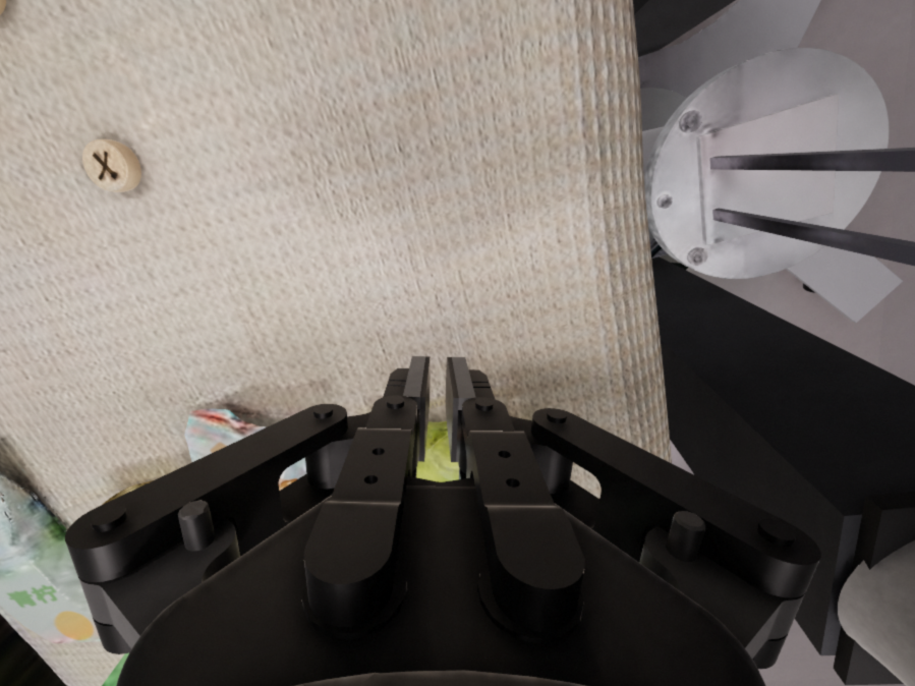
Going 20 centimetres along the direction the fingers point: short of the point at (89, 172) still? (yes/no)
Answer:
no
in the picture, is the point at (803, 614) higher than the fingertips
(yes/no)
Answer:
No.
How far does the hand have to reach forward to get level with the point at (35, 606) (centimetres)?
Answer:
Close to 11.5 centimetres.
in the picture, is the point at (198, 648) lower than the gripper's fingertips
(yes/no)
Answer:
Yes.
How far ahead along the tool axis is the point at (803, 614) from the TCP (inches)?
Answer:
The point at (803, 614) is 4.1 inches ahead.
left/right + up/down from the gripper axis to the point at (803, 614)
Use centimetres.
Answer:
Go 28.9 centimetres right and 24.2 centimetres down.
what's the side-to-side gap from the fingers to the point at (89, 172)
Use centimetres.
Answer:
Roughly 18.1 centimetres left.
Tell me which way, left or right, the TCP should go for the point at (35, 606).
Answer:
Easy: left.
